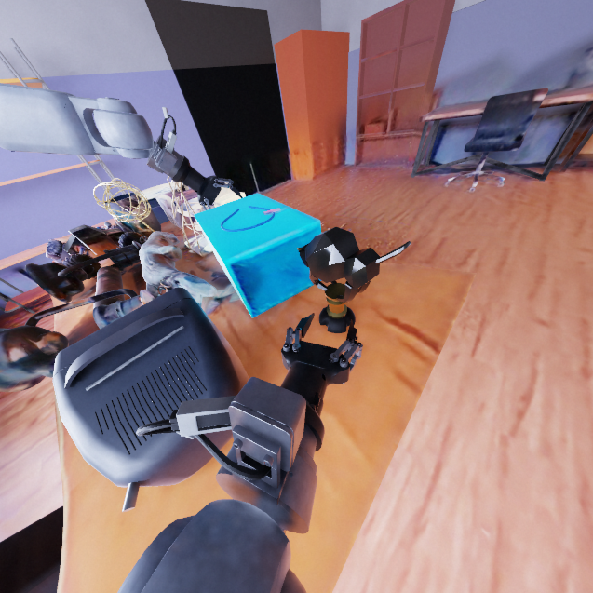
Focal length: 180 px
In this image, which is closer: the surface at (x=44, y=143) or the black faceted sculpture located at (x=339, y=248)?
black faceted sculpture located at (x=339, y=248)
Q: distance between the grey driftwood branch located at (x=157, y=262) and the black faceted sculpture located at (x=339, y=248)? Answer in mm. Just the number.
541
I'd like the distance from the camera to the bright blue box located at (x=281, y=276). Answer in mm. Just the number.
419
Who's closer to the camera, the surface at (x=300, y=263) or the grey driftwood branch located at (x=157, y=262)?
surface at (x=300, y=263)
